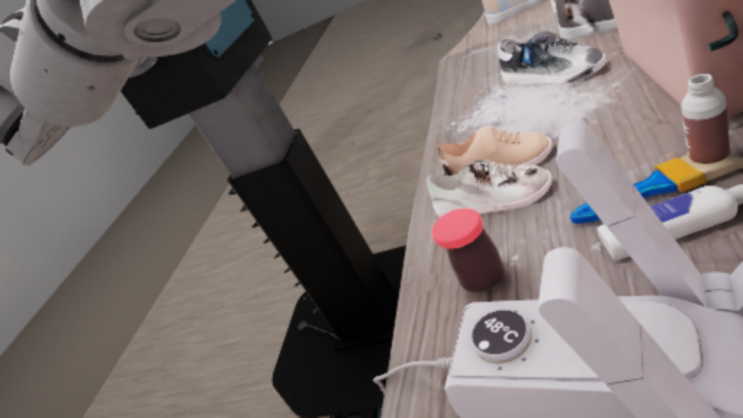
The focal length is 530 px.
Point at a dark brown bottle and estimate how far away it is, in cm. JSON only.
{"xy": [473, 264], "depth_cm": 56.3}
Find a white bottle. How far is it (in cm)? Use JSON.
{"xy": [723, 205], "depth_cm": 50.8}
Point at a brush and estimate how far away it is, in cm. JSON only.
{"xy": [685, 173], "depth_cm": 57.3}
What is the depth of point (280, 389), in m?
1.309
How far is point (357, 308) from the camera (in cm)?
124.7
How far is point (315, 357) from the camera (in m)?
1.344
